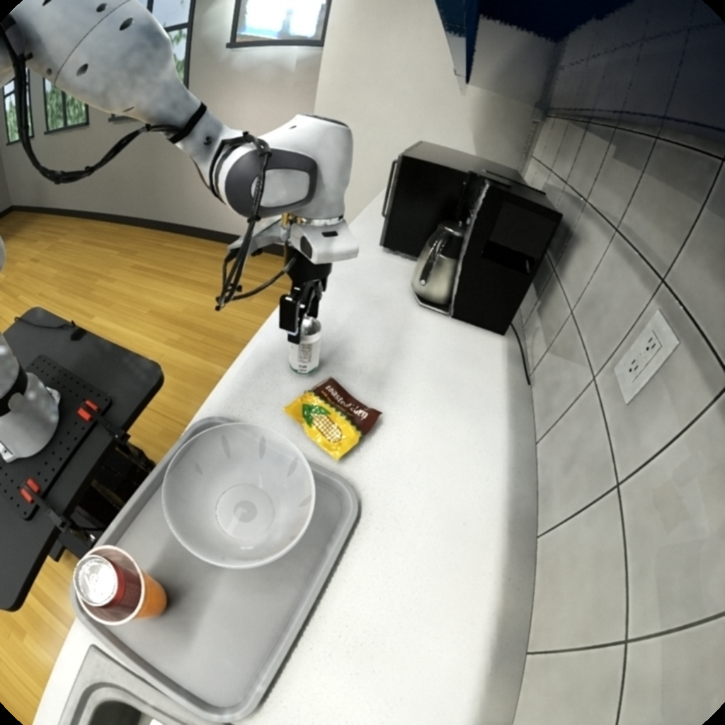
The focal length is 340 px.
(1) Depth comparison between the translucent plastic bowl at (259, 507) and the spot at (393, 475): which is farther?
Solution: The spot at (393, 475) is further away.
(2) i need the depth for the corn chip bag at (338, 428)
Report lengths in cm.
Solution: 55.5 cm, roughly.
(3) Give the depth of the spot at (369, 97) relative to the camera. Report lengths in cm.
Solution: About 137.2 cm.
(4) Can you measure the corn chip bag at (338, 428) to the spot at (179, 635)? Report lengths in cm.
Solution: Straight line: 40.5 cm.
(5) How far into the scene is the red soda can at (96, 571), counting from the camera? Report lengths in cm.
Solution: 22.2 cm from the camera.
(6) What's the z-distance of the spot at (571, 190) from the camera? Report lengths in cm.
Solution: Estimated at 71.6 cm.
